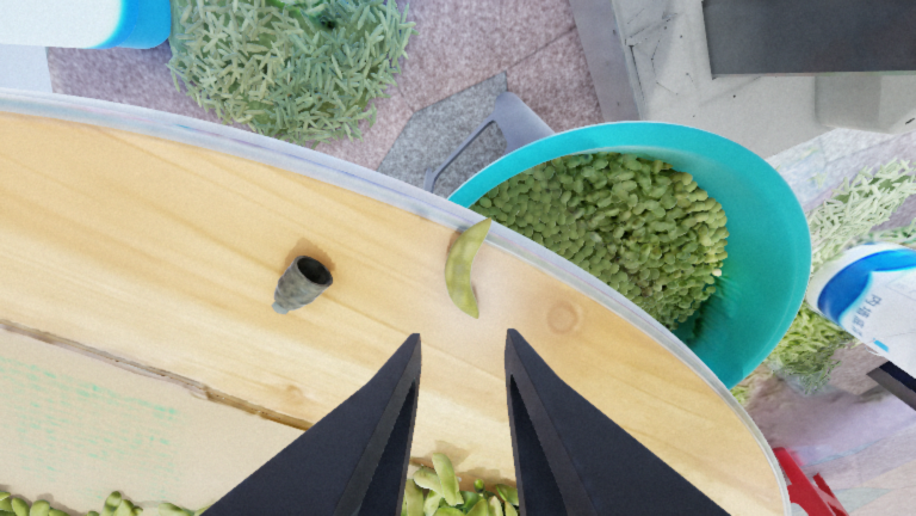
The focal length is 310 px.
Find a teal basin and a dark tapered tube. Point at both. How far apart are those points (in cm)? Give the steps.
Teal basin: pixel (732, 337), depth ~ 33.3 cm
Dark tapered tube: pixel (286, 295), depth ~ 14.6 cm
Gap in the image plane ~ 37.8 cm
Depth gap = 33.3 - 14.6 = 18.7 cm
Distance = sqrt(gap in the image plane**2 + depth gap**2) = sqrt(37.8**2 + 18.7**2) = 42.2 cm
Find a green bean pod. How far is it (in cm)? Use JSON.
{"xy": [468, 249], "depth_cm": 13.7}
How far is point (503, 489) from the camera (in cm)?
24.4
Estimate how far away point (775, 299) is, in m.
0.289
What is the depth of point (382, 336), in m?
0.177
